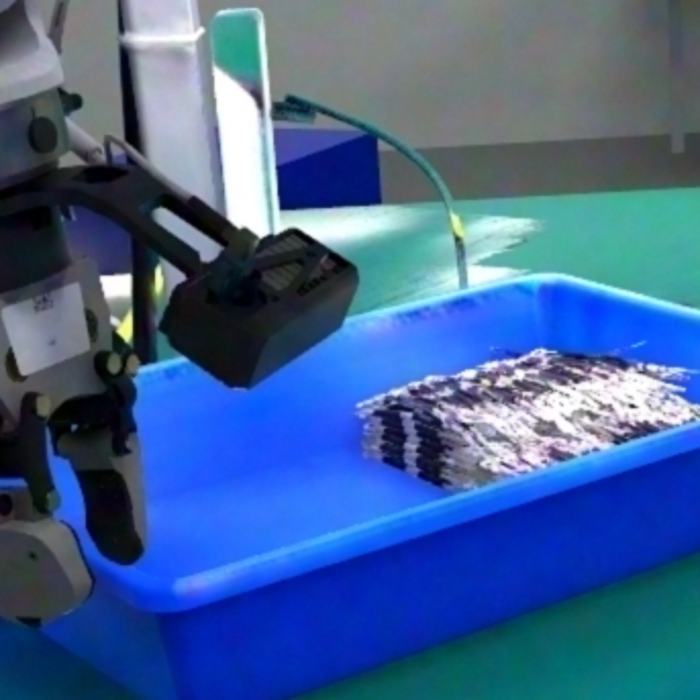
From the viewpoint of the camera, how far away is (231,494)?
1.070 metres

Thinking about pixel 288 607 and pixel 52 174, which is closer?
pixel 52 174

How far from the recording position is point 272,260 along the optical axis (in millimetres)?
664

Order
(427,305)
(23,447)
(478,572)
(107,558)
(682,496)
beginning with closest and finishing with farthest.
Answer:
(23,447)
(107,558)
(478,572)
(682,496)
(427,305)

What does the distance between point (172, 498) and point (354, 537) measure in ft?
0.911

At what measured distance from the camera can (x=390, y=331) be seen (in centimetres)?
113.6

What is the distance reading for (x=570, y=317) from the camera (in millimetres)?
1183

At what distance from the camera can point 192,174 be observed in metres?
1.215

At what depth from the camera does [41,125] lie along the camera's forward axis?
66.9cm

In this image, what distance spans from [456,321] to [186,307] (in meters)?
0.535

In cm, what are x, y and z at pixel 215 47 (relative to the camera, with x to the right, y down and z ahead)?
(-8.0, -18.0, 119.0)

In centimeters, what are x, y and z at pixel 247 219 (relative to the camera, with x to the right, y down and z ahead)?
(-6.2, -8.0, 121.6)

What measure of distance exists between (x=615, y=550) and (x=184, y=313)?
1.107 ft

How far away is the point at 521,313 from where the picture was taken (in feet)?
3.902

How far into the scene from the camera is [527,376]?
109.2 cm

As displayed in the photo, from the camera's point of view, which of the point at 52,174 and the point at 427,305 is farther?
the point at 427,305

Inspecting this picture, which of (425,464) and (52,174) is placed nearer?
(52,174)

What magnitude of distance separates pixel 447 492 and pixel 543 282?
0.649 feet

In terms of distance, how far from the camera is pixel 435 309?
3.784 ft

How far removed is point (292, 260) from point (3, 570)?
15.1 cm

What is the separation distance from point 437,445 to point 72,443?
0.350 metres

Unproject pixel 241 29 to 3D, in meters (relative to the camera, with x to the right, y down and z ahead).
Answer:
(-0.064, -0.190, 1.185)

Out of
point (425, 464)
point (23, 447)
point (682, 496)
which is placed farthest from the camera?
point (425, 464)
